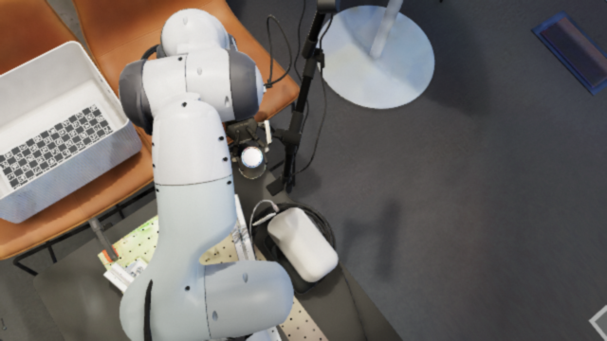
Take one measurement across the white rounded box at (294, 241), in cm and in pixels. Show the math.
Actual size ≈ 17.2 cm
Edge pixels: (277, 215), (320, 279)
Apparent size = √((320 - 277)² + (279 - 215)²) = 77 px
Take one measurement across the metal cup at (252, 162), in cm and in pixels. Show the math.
Actual size ≈ 8.9 cm
Edge pixels: (252, 145), (252, 179)
Apparent size = 179 - 145 = 34 px
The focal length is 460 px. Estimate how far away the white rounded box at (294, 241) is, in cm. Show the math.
Distance = focal length · actual size / apparent size = 460 · 17.2 / 77 = 102.8 cm
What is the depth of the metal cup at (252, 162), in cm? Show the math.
Distance = focal length · actual size / apparent size = 460 · 8.9 / 34 = 120.4 cm
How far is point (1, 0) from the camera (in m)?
1.08
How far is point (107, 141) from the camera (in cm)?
108.1
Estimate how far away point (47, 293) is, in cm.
104.9
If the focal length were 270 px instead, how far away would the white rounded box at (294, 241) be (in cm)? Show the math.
Distance = focal length · actual size / apparent size = 270 · 17.2 / 77 = 60.3 cm
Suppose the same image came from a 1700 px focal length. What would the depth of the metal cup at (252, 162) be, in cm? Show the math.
Distance = focal length · actual size / apparent size = 1700 · 8.9 / 34 = 445.0 cm
